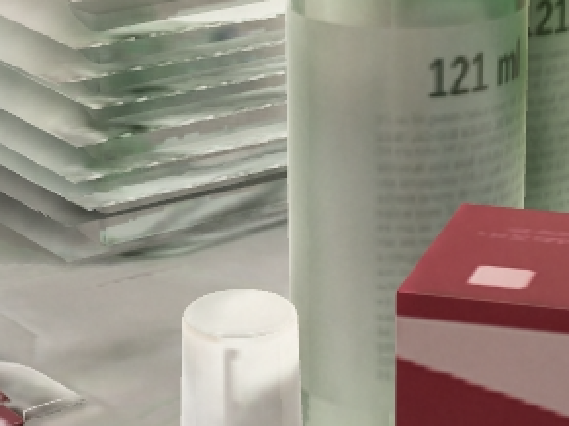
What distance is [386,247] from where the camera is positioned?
413mm

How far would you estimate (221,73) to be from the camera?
58.1cm

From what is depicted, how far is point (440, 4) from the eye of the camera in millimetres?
398

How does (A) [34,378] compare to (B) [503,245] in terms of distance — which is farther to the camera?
(A) [34,378]

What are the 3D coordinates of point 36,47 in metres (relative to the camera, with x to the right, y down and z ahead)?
(-0.062, -0.041, 0.567)

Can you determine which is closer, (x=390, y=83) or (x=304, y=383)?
(x=390, y=83)

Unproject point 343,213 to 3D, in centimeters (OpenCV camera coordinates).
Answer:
(1.1, 0.0, 41.4)

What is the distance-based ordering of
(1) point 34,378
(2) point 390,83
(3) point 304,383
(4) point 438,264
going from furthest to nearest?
(1) point 34,378, (3) point 304,383, (2) point 390,83, (4) point 438,264

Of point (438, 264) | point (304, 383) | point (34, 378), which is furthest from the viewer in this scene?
point (34, 378)

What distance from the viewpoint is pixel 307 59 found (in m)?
0.410

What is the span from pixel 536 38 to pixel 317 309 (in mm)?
70

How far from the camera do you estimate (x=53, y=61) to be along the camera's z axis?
0.562 meters

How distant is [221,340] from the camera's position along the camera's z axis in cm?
31.9

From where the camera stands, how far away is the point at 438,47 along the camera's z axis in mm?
401

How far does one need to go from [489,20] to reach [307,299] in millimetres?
64

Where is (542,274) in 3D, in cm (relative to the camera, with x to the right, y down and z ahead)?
(3.1, 0.7, 27.2)

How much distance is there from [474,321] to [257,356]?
60mm

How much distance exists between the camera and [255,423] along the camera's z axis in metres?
0.322

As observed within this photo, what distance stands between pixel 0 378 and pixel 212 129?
4.47 inches

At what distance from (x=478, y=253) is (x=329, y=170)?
0.443 ft

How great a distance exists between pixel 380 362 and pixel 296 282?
0.023 meters

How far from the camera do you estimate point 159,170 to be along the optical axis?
22.83 inches
